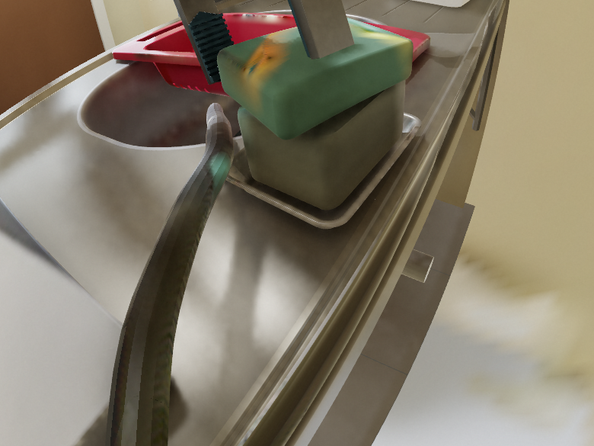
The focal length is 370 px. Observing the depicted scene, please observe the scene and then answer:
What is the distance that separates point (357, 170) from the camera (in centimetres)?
22.0

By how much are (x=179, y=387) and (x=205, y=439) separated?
0.028 metres

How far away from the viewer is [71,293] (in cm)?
15.8

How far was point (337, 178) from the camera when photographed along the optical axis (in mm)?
203

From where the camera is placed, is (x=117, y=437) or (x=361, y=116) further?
(x=361, y=116)

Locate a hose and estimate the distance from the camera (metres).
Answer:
(138,354), 0.097 metres

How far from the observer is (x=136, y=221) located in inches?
9.20

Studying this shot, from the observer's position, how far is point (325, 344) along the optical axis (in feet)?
0.394

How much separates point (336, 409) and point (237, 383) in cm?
100.9

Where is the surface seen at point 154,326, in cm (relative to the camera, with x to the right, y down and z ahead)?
(-4.4, 3.2, 10.6)

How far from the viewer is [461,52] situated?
0.404 meters

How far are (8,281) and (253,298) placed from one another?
14.4cm

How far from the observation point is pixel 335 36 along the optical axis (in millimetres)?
143

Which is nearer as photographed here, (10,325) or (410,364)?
(10,325)

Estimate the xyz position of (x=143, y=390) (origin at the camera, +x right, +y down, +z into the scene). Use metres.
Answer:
(-0.043, 0.046, 0.089)

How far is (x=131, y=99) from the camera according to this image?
49.2 centimetres

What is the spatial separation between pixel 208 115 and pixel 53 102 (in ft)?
0.994
